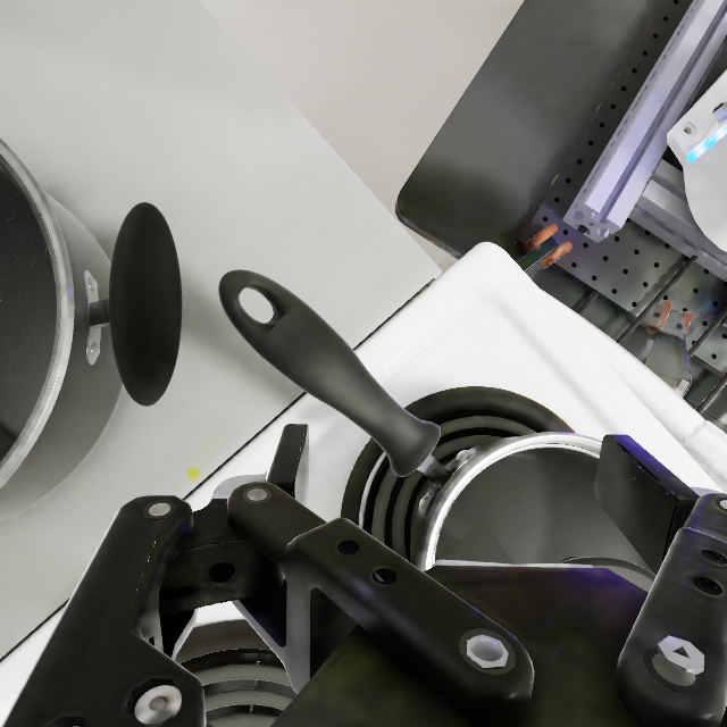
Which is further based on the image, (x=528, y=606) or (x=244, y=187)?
(x=244, y=187)

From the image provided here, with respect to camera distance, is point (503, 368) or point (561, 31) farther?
point (561, 31)

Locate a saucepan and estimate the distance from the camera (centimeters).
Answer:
[295,322], 24.5 centimeters

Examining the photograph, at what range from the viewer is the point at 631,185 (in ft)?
1.695

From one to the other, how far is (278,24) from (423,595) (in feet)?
5.199

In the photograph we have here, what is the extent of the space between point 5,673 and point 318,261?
1.044ft

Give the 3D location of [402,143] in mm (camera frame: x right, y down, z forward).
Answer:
(101, -565, 1356)

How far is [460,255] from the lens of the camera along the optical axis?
559mm

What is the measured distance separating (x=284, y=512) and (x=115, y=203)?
321 mm

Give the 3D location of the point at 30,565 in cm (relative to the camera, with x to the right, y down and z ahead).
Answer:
(-20.5, 12.4, 32.4)

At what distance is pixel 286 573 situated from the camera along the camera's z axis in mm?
93

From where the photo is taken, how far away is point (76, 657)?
0.070 m

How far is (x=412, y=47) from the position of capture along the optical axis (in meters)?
1.387

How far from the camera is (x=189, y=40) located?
0.370m

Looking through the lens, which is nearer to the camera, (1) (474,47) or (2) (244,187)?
(2) (244,187)

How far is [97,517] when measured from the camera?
1.085 ft

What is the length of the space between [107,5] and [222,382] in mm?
276

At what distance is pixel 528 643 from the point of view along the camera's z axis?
0.078 m
